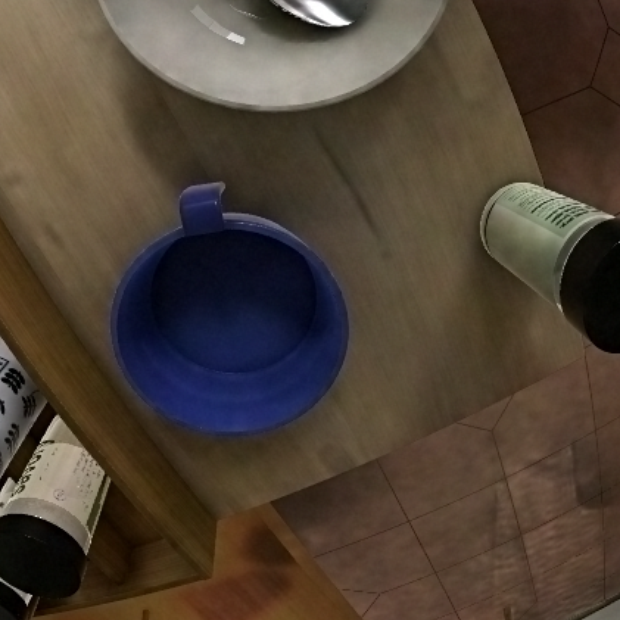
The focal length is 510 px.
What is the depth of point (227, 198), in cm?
24.9
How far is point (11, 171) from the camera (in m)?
0.240
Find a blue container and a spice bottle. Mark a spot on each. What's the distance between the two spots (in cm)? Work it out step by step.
Blue container: pixel (270, 339), depth ≈ 27.9 cm
Spice bottle: pixel (71, 473), depth ≈ 23.9 cm
Offset in the image plane ≈ 12.1 cm
Depth offset = 27.9 − 23.9 = 4.0 cm
Total distance = √(offset in the image plane² + depth offset²) = √(12.1² + 4.0²) = 12.7 cm
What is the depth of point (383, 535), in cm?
163.8
